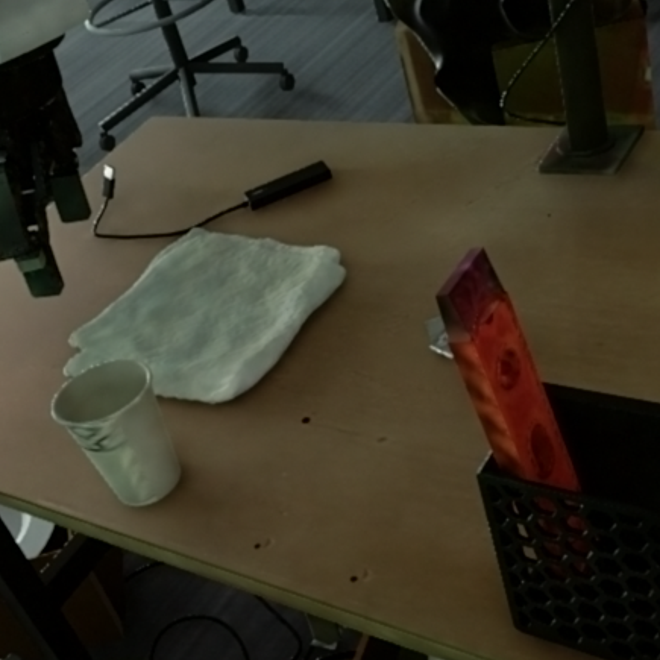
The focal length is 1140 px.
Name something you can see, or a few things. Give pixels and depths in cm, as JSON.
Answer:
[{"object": "long orange bar", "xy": [507, 414], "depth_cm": 59.6}, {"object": "black box", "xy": [645, 513], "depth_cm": 56.0}, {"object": "white towel", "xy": [207, 304], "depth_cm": 103.7}]

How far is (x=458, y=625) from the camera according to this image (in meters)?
0.700

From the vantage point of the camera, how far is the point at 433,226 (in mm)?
1068

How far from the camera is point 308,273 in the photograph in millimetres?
1027

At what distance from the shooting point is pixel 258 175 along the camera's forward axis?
1.243m

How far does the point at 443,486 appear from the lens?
0.798m

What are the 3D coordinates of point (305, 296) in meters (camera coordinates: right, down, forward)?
(-0.022, -0.029, 1.002)

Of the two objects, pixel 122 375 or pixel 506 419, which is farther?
pixel 122 375

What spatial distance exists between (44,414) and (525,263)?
17.26 inches

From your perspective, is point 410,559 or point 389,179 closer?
point 410,559

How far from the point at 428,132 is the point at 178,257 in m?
0.306

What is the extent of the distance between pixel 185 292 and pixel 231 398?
0.548 ft

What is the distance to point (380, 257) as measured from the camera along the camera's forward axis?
3.447 feet

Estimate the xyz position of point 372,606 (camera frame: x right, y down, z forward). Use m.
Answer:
(0.027, 0.177, 0.728)

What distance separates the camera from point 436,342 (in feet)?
3.043

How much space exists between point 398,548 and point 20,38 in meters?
0.403

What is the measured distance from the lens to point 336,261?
3.427ft

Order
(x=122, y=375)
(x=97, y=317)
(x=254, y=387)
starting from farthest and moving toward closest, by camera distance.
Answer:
(x=97, y=317) → (x=254, y=387) → (x=122, y=375)
